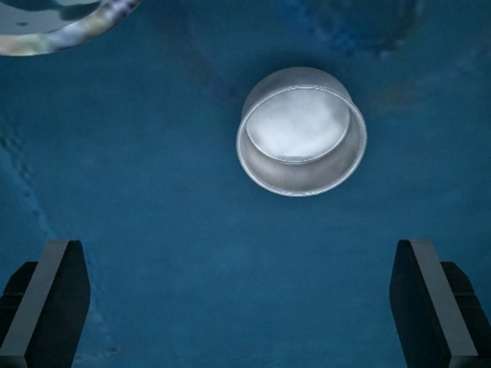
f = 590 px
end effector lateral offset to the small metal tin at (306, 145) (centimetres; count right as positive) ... 2.8
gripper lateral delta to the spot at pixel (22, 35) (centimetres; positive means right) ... -6.2
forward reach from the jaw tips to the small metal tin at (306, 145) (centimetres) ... 10.6
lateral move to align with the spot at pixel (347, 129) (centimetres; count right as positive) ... 4.5
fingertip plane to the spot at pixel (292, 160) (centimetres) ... 10.6
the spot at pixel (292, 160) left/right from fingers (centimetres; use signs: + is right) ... 2.2
